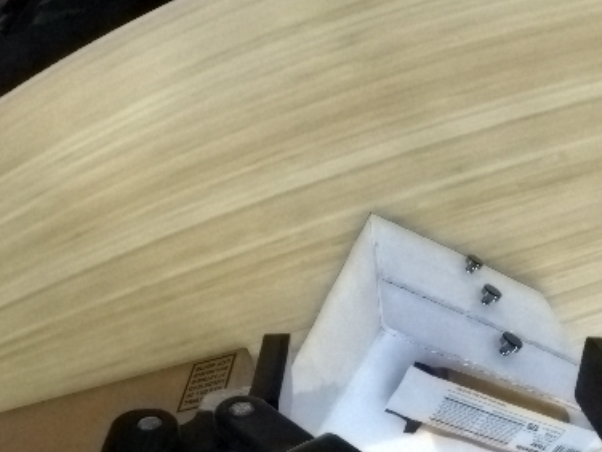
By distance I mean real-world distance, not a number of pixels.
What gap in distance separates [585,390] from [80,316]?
1.450ft

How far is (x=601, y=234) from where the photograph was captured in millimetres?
415

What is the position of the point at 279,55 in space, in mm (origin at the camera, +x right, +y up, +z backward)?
(-16, 121, -386)

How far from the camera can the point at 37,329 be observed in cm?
49.0

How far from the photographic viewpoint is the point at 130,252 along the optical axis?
0.45 meters

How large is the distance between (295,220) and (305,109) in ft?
0.28

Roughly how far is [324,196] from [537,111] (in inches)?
6.77

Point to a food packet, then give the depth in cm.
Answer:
(500, 415), 26.9 cm

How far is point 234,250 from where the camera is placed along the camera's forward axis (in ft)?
1.46

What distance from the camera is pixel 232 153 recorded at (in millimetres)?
415

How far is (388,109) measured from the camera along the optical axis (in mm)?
395

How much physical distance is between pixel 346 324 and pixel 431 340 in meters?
0.08

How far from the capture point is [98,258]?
17.98 inches

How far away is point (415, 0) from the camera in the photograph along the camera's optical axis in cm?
36.4

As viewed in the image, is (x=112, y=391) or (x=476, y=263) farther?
(x=112, y=391)

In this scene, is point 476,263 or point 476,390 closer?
point 476,390

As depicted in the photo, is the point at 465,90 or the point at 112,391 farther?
the point at 112,391

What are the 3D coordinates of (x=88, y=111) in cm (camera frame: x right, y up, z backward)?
(-16.3, 9.2, -40.9)
